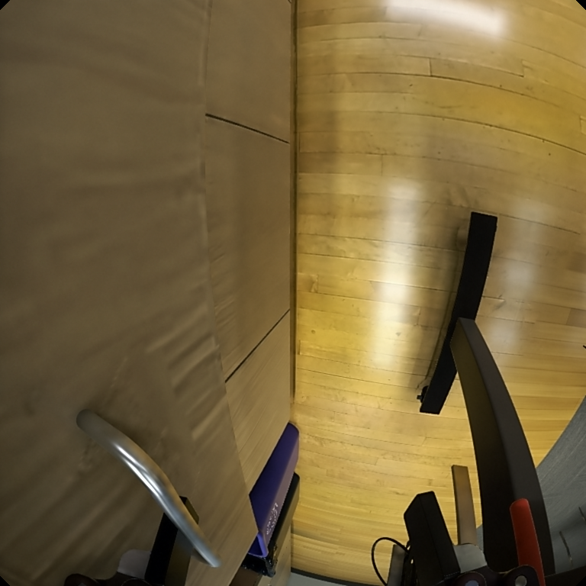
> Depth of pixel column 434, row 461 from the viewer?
about 910 millimeters
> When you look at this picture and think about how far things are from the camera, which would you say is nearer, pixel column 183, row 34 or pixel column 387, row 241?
pixel column 183, row 34
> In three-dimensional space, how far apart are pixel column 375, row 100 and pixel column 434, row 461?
about 1289 millimeters
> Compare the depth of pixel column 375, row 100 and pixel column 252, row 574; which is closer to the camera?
pixel column 375, row 100
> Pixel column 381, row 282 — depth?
about 756 millimeters
